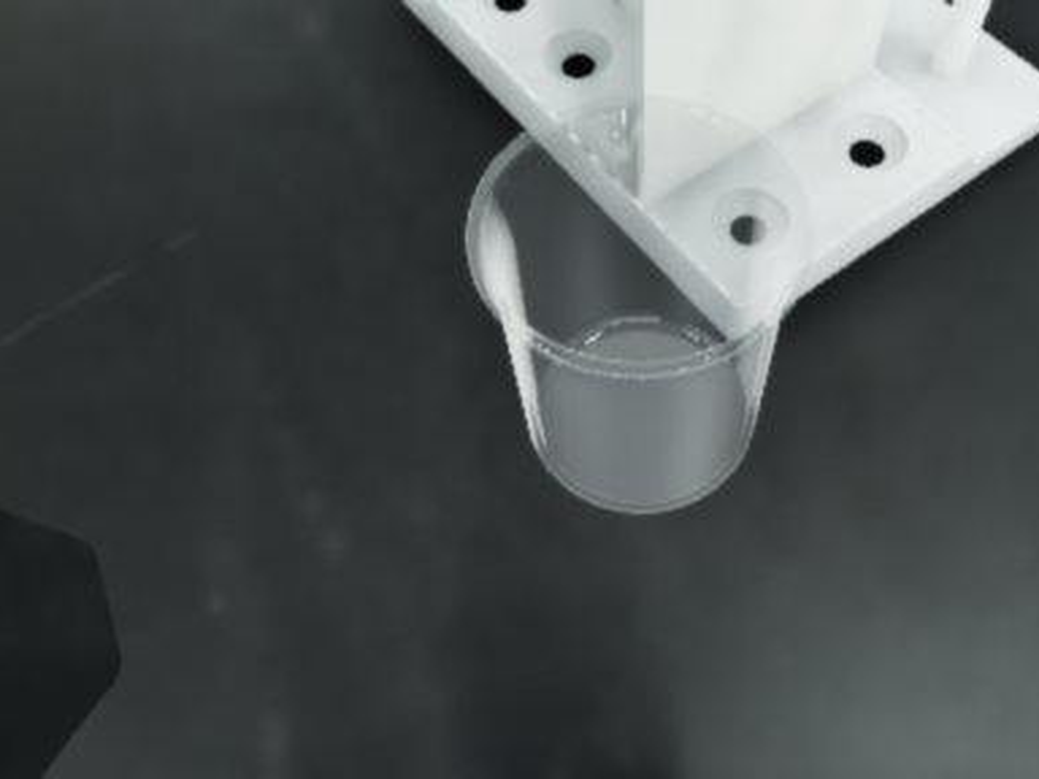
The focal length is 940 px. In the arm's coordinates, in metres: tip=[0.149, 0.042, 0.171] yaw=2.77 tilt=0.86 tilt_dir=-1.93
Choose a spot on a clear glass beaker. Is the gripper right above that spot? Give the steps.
Clear glass beaker: at (650, 377)
Spot straight below the gripper: (622, 751)
Error right in the image ≈ 0.004 m
Error up in the image ≈ 0.038 m
Image right, in the arm's axes = (cos(yaw), sin(yaw)) = (cos(2.77), sin(2.77)) = (-0.932, 0.363)
Image up, in the arm's axes = (-sin(yaw), cos(yaw)) = (-0.363, -0.932)
Move = error right · image right + error up · image up = 0.004 · (-0.932, 0.363) + 0.038 · (-0.363, -0.932) = (-0.018, -0.034) m
New position = tip + move = (0.149, 0.042) + (-0.018, -0.034) = (0.131, 0.008) m
Length of the move = √((-0.018)² + (-0.034)²) = 0.038 m
Lined up (within 0.02 m)? 0.038 ≥ 0.02, so no
